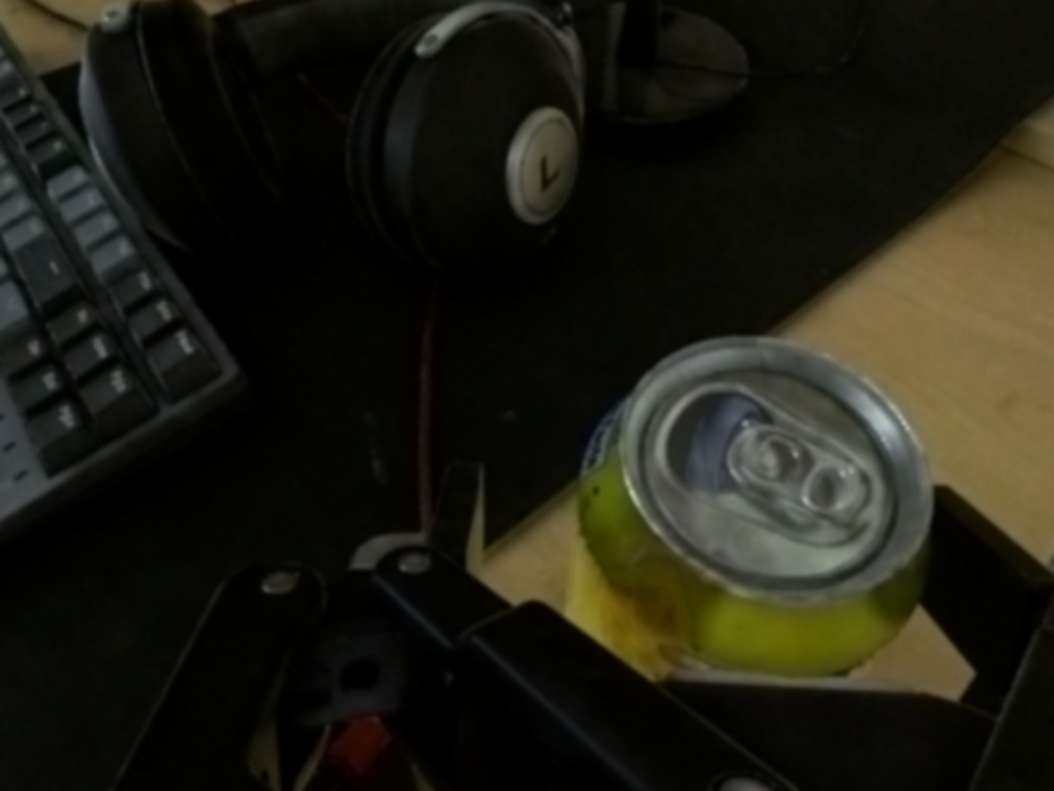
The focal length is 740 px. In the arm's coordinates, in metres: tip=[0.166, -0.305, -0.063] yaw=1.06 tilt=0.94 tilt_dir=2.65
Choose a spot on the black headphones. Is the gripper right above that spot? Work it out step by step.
Black headphones: pixel (165, 109)
Where the gripper would land: (665, 533)
Gap right in the image ≈ -0.168 m
Gap up in the image ≈ 0.140 m
Image right, in the arm's axes = (cos(yaw), sin(yaw)) = (cos(1.06), sin(1.06)) = (0.489, 0.872)
Image up, in the arm's axes = (-sin(yaw), cos(yaw)) = (-0.872, 0.489)
Move = gap right · image right + gap up · image up = -0.168 · (0.489, 0.872) + 0.140 · (-0.872, 0.489) = (-0.204, -0.078) m
Goal = tip + move = (0.166, -0.305) + (-0.204, -0.078) = (-0.038, -0.383) m
Length of the move = √((-0.204)² + (-0.078)²) = 0.218 m
Lined up (within 0.02 m)? 0.218 ≥ 0.02, so no
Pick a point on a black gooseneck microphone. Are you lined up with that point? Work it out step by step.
Black gooseneck microphone: pixel (640, 94)
Where the gripper would land: (665, 533)
Gap right in the image ≈ 0.012 m, after correcting for the viewing angle (in raw pixels, the point is left of the landing spot)
Gap up in the image ≈ 0.257 m
Image right, in the arm's axes = (cos(yaw), sin(yaw)) = (cos(1.06), sin(1.06)) = (0.489, 0.872)
Image up, in the arm's axes = (-sin(yaw), cos(yaw)) = (-0.872, 0.489)
Move = gap right · image right + gap up · image up = 0.012 · (0.489, 0.872) + 0.257 · (-0.872, 0.489) = (-0.218, 0.136) m
Goal = tip + move = (0.166, -0.305) + (-0.218, 0.136) = (-0.052, -0.169) m
Length of the move = √((-0.218)² + 0.136²) = 0.257 m
Lined up (within 0.02 m)? 0.257 ≥ 0.02, so no
